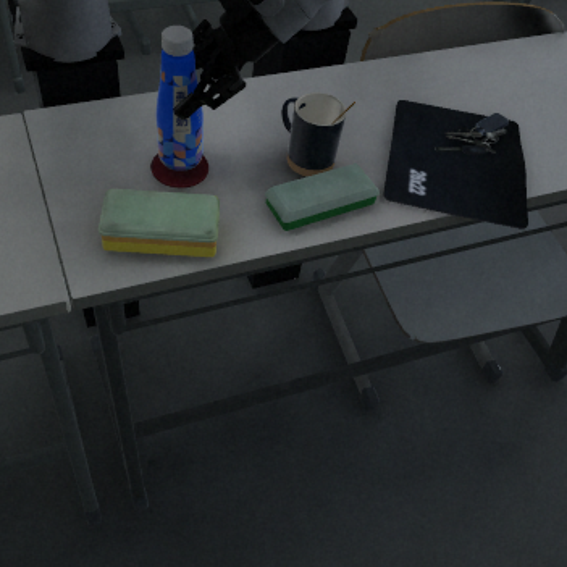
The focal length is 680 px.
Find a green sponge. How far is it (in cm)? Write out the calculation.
Location: (340, 189)
Endpoints: (271, 211), (371, 180)
Span in the image = √((371 - 271)² + (211 - 180)²) = 105 px
Real span ≈ 15.9 cm
Distance from the camera = focal length · real span / span in the image = 680 · 15.9 / 105 = 103.0 cm
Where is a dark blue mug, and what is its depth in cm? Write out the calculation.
Location: (315, 107)
Endpoints: (289, 137), (342, 129)
Span in the image = √((342 - 289)² + (137 - 129)²) = 54 px
Real span ≈ 8.1 cm
Distance from the camera = focal length · real span / span in the image = 680 · 8.1 / 54 = 102.0 cm
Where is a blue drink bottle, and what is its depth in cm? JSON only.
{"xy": [188, 141], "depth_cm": 99.7}
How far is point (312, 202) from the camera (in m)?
0.994
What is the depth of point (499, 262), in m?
1.478
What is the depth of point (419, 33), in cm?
133.0
